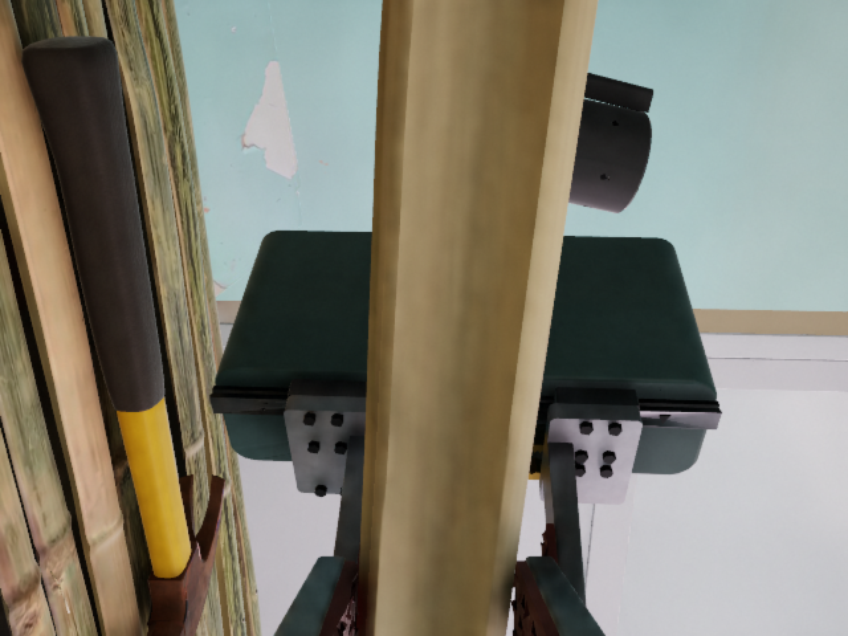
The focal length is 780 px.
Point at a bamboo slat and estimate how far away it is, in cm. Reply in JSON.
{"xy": [463, 488], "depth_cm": 13.6}
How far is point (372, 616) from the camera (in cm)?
14.1
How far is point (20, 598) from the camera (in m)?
0.300
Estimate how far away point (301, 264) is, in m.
0.273
